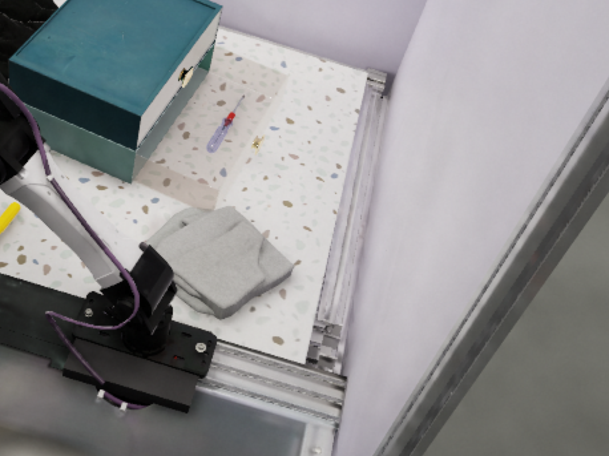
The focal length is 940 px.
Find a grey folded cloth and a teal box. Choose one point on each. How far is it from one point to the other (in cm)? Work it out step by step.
Grey folded cloth: at (214, 253), depth ≈ 145.1 cm
Teal box: at (152, 67), depth ≈ 152.2 cm
Offset across the image ≈ 31.2 cm
Depth offset = 152.2 - 145.1 = 7.1 cm
Distance = √(offset across the image² + depth offset²) = √(31.2² + 7.1²) = 32.0 cm
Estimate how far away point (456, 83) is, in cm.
121.8
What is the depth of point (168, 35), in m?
1.583
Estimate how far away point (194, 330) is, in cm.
135.5
